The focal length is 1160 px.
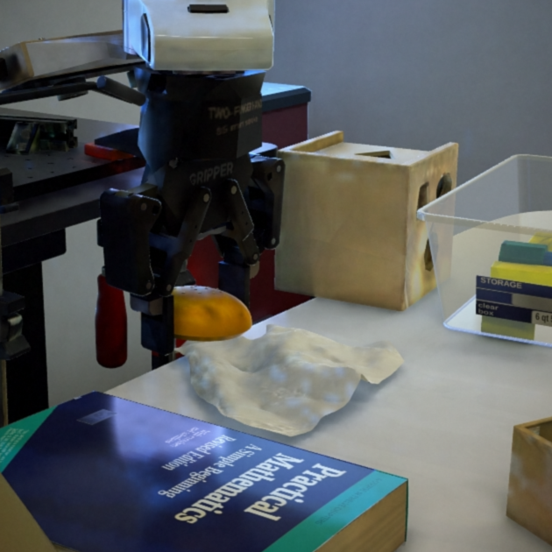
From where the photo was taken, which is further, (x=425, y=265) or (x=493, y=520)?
(x=425, y=265)

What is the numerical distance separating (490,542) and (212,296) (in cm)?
22.5

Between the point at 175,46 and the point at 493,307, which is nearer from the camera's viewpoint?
the point at 175,46

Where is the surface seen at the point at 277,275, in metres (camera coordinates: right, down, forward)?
(0.001, 0.000, 1.174)

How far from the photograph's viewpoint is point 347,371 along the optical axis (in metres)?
0.880

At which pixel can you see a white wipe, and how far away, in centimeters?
(258, 392), 89.9 centimeters

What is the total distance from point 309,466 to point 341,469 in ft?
0.062

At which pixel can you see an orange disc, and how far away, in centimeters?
[230,318], 70.4 centimeters

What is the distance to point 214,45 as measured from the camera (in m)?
0.587

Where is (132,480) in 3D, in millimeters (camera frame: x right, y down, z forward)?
(-82, 117, 662)

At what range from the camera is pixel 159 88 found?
658 mm

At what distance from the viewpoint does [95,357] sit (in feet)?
8.306

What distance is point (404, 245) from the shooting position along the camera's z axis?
1.100 meters

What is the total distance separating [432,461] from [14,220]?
0.344 m

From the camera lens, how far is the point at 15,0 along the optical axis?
215.5 cm

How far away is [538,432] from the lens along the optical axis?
709 millimetres

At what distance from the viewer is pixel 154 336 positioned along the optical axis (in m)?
0.695

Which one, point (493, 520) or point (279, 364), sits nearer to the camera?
point (493, 520)

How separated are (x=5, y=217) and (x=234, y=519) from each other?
1.088 ft
